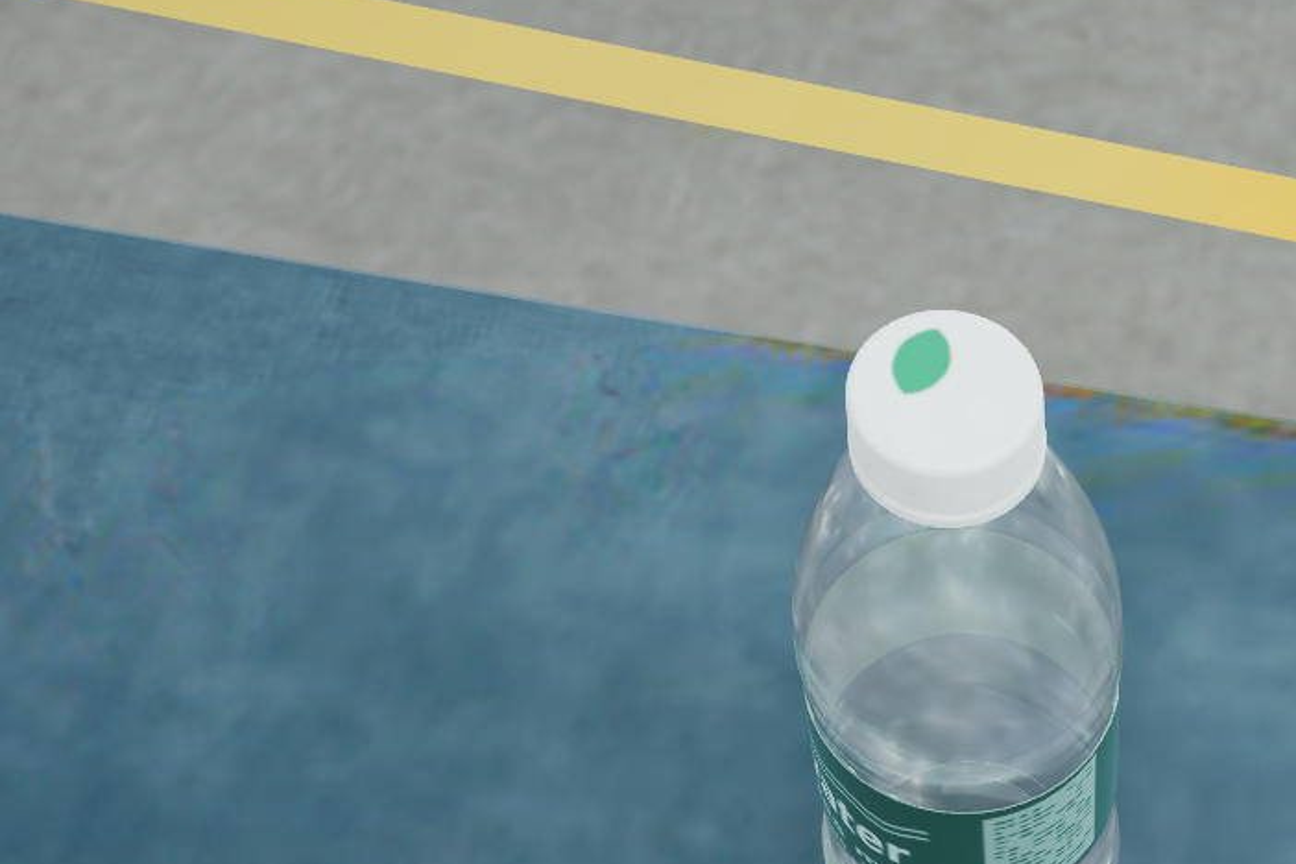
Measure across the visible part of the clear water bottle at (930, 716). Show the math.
True size ~ 6.0 cm
Endpoints: (807, 720), (1118, 711)
Apparent size = sqrt((1118 - 807)**2 + (720 - 711)**2) = 311 px
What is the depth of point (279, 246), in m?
1.619
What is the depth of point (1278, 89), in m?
1.712
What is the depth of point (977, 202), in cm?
165.6
